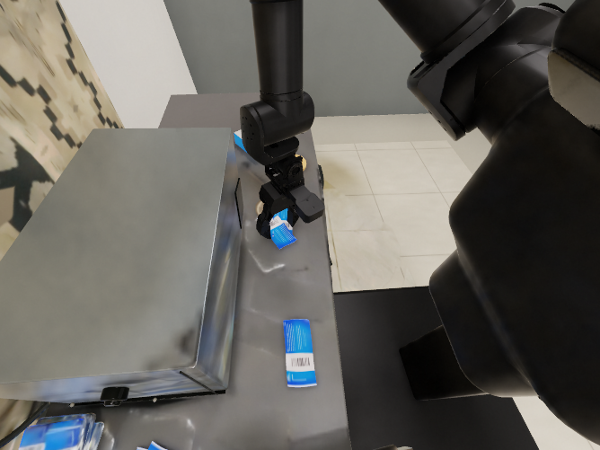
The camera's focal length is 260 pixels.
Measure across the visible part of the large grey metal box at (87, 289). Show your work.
Physical size: about 49.4 cm
Edge pixels: (87, 136), (87, 405)
Apparent size = 405 - 136 = 269 px
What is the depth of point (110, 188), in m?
0.47
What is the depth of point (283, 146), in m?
0.51
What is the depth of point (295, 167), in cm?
51.8
